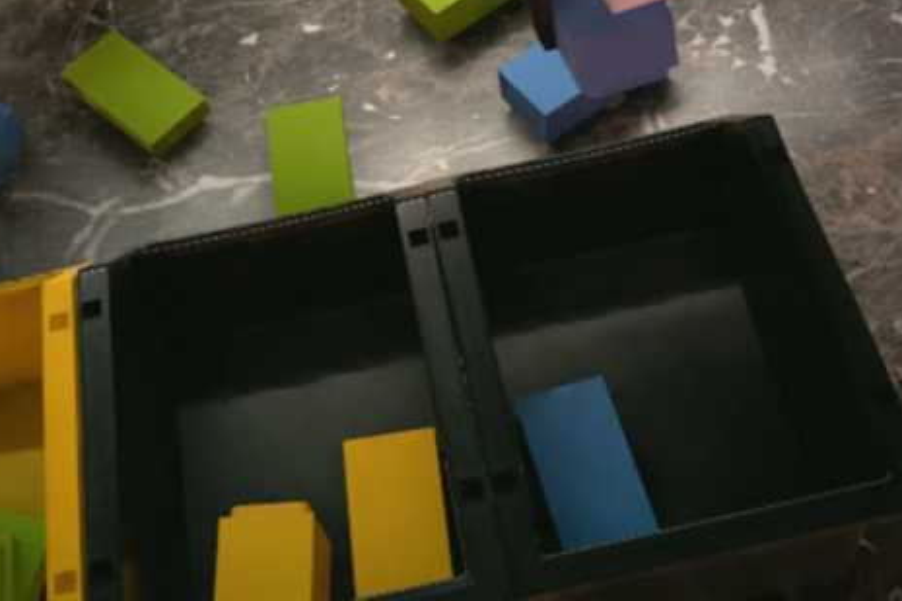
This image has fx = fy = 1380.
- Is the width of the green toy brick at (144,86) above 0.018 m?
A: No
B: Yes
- B
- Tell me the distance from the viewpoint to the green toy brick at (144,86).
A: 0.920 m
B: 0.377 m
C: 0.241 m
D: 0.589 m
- D
